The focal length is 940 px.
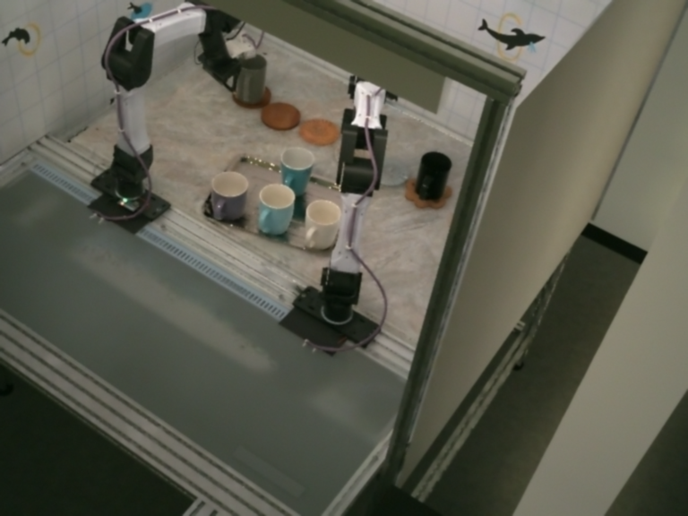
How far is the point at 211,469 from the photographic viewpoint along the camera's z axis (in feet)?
6.013

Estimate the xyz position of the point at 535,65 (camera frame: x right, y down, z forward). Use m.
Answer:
(0.487, -0.489, 2.404)

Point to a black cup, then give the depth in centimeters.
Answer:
[427, 178], 235.6 centimeters

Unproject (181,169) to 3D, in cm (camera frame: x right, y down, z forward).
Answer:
(-41.4, -22.4, 240.1)

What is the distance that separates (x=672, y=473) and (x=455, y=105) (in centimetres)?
130.3

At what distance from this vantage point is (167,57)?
2.724 meters

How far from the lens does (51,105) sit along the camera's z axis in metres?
2.391

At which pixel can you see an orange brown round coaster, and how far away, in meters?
[309, 133], 2.548 meters

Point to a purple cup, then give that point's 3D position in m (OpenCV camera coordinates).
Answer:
(234, 187), at (-0.269, -0.173, 2.317)

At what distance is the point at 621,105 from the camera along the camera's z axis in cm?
200.5

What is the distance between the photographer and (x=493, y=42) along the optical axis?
7.990 ft

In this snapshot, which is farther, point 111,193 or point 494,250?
point 111,193

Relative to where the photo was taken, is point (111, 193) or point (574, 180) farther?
point (111, 193)

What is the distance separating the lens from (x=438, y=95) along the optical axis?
1.235 metres

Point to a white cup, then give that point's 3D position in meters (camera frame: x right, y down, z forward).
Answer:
[322,220], at (-0.051, -0.089, 2.273)

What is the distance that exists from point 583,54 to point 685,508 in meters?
1.860

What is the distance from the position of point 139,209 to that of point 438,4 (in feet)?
3.072

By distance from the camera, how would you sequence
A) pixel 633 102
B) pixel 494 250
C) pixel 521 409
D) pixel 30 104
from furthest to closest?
pixel 521 409 → pixel 30 104 → pixel 633 102 → pixel 494 250

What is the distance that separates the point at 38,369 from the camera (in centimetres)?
194.2

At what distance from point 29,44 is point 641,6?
138.7 centimetres

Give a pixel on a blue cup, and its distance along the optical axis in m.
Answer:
(299, 178), 2.319 m

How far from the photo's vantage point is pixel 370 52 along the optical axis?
1.256 m
